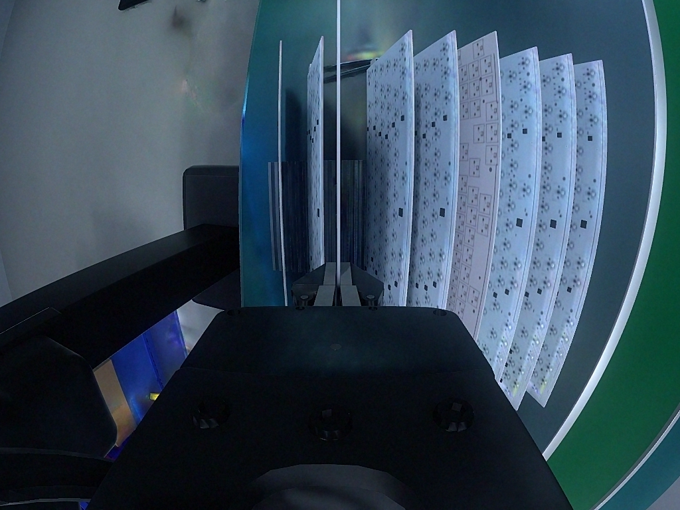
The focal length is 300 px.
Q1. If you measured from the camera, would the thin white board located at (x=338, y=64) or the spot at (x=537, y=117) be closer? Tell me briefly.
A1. Closer: the thin white board located at (x=338, y=64)

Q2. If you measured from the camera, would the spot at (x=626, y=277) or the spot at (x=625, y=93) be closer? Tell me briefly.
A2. Closer: the spot at (x=625, y=93)

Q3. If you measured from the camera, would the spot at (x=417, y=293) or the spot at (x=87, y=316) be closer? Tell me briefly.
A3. Closer: the spot at (x=417, y=293)

